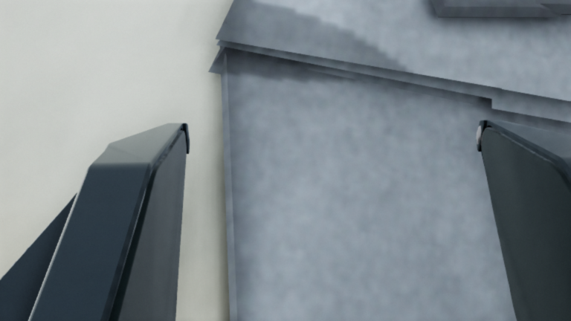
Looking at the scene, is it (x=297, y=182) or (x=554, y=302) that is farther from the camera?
(x=297, y=182)

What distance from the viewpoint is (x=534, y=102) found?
14.6 cm

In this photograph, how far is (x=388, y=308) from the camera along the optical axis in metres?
0.129

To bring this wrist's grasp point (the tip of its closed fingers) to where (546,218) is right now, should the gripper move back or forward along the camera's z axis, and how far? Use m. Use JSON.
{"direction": "back", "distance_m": 0.025}

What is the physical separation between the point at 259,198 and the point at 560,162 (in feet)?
0.222

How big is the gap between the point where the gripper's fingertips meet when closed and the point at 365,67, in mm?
41

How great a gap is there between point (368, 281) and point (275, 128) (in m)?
0.036

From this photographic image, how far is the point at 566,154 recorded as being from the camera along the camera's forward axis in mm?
79

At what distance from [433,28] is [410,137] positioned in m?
0.024

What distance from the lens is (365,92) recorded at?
14.5 centimetres

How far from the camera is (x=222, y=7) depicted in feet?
0.504

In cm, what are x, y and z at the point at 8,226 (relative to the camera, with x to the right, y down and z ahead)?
(-5.3, 1.3, 12.9)

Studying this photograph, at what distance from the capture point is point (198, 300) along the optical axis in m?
0.129

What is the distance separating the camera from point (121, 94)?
14.2cm

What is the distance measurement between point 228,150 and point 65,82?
3.8 centimetres

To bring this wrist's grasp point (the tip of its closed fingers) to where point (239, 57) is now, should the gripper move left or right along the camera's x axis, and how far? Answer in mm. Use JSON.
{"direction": "left", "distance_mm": 19}

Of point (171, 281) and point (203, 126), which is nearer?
point (171, 281)

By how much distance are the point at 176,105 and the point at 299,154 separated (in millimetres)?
29

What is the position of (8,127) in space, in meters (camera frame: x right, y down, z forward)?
(-0.056, -0.007, 0.136)

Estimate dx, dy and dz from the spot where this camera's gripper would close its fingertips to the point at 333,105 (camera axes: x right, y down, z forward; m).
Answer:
(0.001, -0.004, 0.038)

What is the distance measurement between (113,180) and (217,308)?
0.203 feet

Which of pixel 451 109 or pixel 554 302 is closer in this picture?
pixel 554 302

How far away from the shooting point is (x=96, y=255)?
0.063 meters

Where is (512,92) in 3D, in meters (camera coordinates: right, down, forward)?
(0.050, -0.015, 0.146)

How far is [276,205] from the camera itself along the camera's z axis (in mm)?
133
